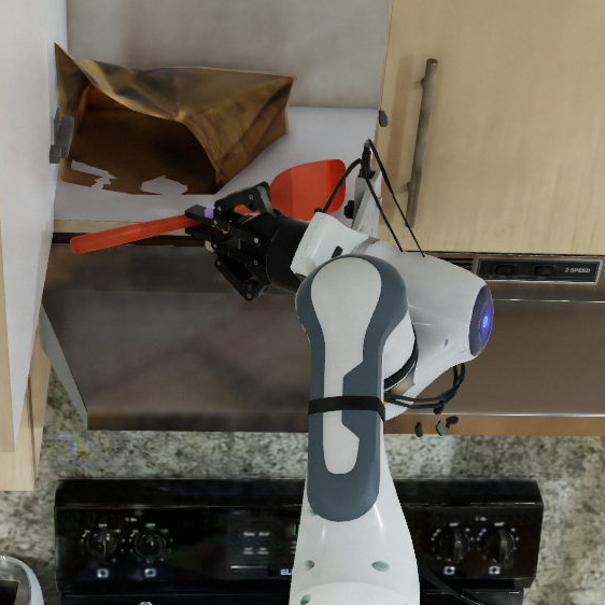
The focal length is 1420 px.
farther from viewpoint the range knob located at (453, 538) vs the point at (407, 163): the range knob located at (453, 538)
true distance the brown paper bag located at (144, 127) to the point at (529, 52): 0.53m
the point at (234, 407)–the range knob located at (453, 538) distance: 0.73m
depth reading for the brown paper bag located at (144, 127): 1.78m
depth reading for the point at (216, 72): 1.76m
the point at (529, 52) distance to camera: 1.48m
